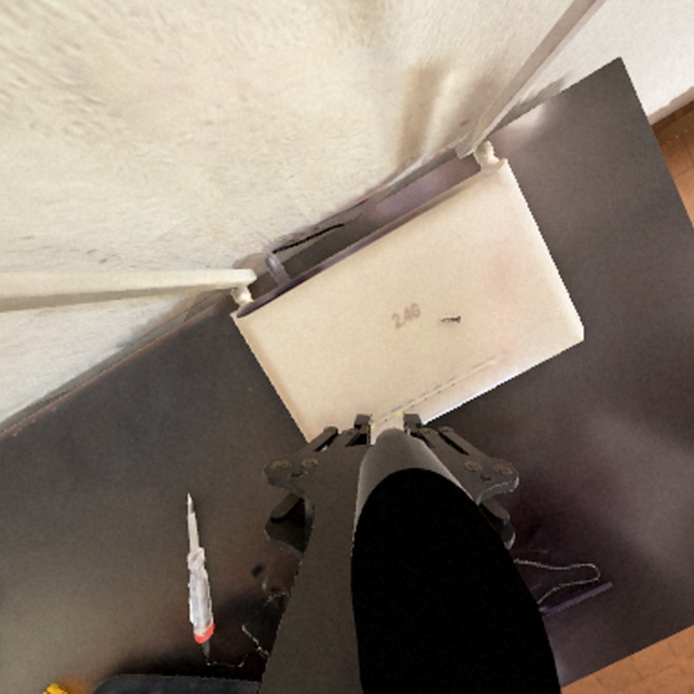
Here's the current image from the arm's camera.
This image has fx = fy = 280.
### In the direction the gripper is pointing, how far off is the clear tester screwdriver at (205, 609)? Report lengths in cm.
4.5

### Give me the in-plane correction for aiming the gripper at the white router at (429, 365). Report lengths in cm. Count right and up as positive.
[2.8, 3.4]

### Give the two-axis move, ignoring depth, that centers the gripper on the clear tester screwdriver at (205, 609). Report lengths in cm. Use signs: + is right and up.
[-15.2, -17.9]

